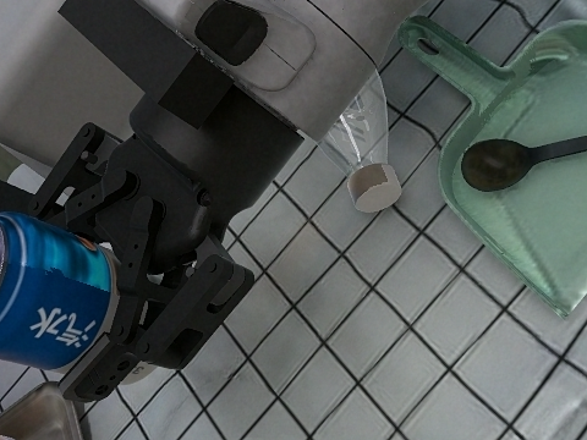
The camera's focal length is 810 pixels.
Along the camera's viewing axis, the black spoon seen at (515, 160) is 0.493 metres out.
The segment joining the black spoon seen at (515, 160) and the spot at (479, 308) has a length of 0.093 metres.
In this image, the depth of the spot at (292, 28) is roughly 0.346 metres.
The camera is separated from the spot at (511, 290) by 0.473 metres.
The z-distance from the camera to the spot at (502, 159) is 0.498 metres.
Measured from the camera, the closer of the spot at (323, 133) and the spot at (457, 419) is the spot at (323, 133).
